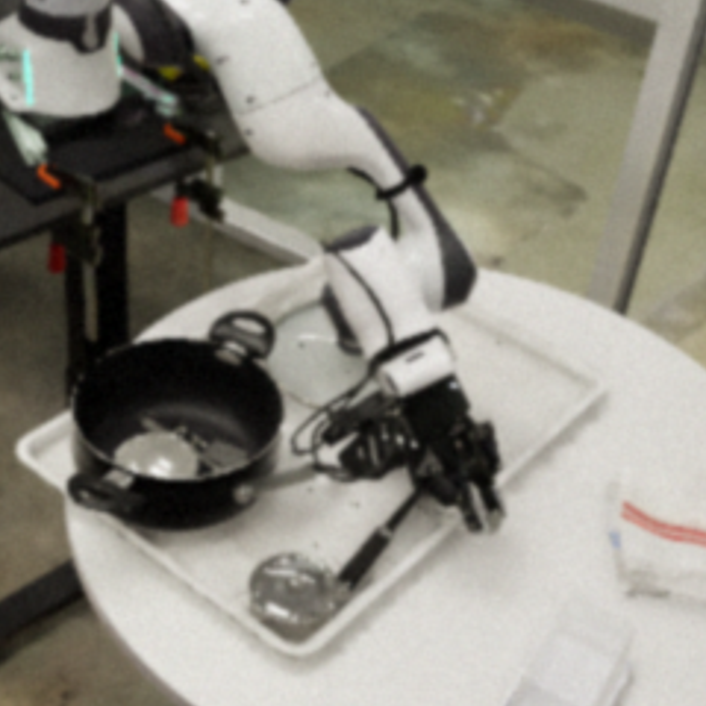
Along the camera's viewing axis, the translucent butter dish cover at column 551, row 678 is 5 ft out.
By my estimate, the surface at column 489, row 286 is 7 ft from the camera.
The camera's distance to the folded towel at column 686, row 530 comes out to 5 ft.
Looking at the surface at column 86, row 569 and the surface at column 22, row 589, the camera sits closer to the surface at column 86, row 569.
